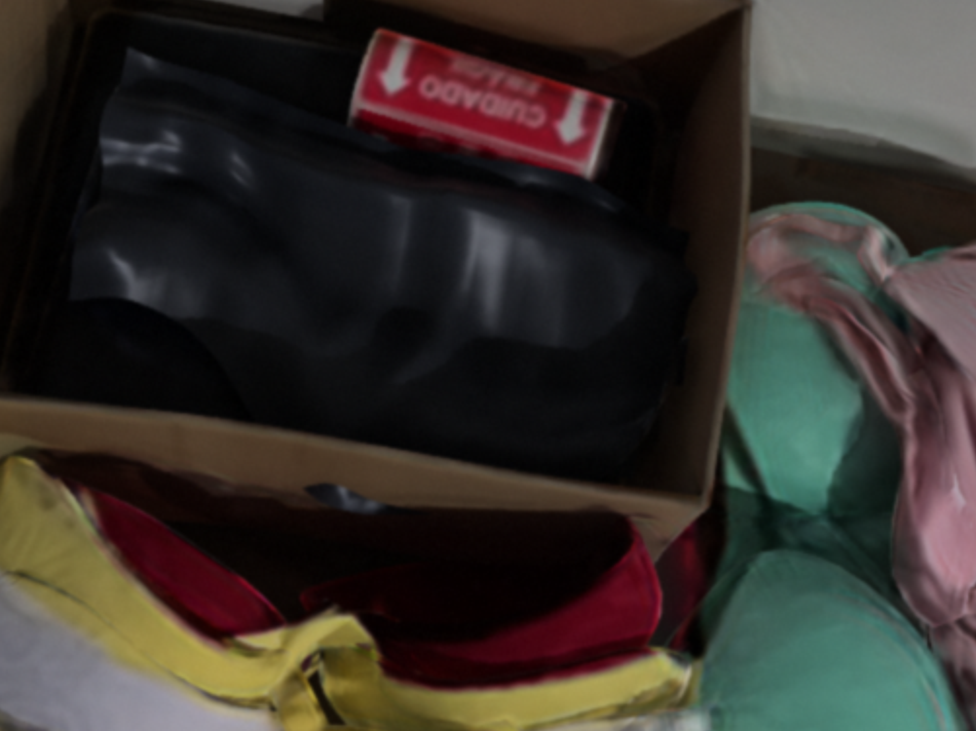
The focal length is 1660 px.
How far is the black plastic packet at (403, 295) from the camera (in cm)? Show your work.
Physical size ≈ 24.6 cm
Edge pixels: (93, 207), (683, 375)
Size in the image = √((683 − 93)² + (375 − 207)²) = 613 px
Depth = focal length × physical size / size in the image = 1660 × 24.6 / 613 = 66.6 cm
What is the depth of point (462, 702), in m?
0.594
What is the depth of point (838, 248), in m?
0.741
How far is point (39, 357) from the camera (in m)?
0.657
